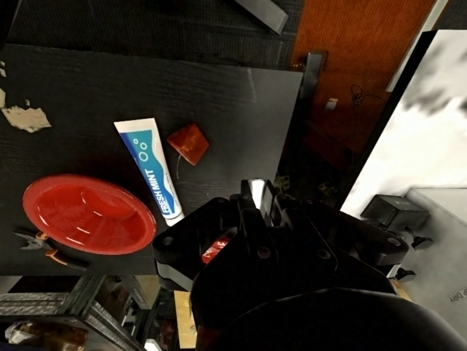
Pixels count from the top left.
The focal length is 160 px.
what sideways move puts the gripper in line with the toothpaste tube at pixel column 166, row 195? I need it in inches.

4.9 in to the left.

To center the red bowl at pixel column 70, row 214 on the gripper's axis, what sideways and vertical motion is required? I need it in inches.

11.7 in to the left; 3.5 in down.

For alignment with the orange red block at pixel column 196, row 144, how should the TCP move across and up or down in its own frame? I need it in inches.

2.8 in to the left; 1.3 in up.

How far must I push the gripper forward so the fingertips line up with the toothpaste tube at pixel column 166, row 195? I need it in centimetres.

Approximately 7.7 cm.

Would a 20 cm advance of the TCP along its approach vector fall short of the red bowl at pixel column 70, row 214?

No.

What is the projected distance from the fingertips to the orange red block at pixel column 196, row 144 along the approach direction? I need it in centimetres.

Approximately 6.8 cm.

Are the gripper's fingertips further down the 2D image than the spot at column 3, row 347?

No.

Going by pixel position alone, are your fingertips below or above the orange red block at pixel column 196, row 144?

Below.

